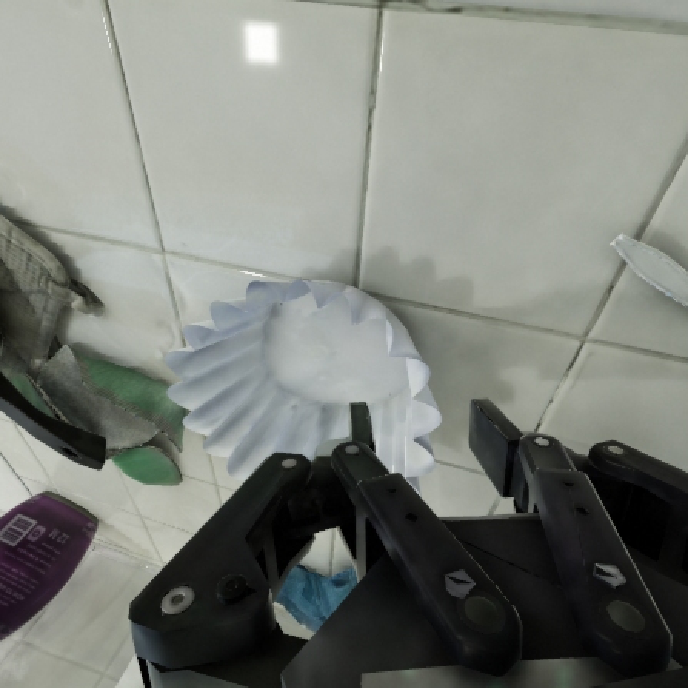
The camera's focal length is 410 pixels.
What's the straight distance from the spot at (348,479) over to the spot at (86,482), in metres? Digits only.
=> 0.455
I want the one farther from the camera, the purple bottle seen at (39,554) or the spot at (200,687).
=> purple bottle seen at (39,554)
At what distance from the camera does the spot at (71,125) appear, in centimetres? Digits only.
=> 20.7
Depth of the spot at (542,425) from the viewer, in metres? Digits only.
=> 0.225
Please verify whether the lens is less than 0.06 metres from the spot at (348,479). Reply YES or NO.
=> NO
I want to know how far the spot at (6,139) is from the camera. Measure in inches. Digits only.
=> 8.8
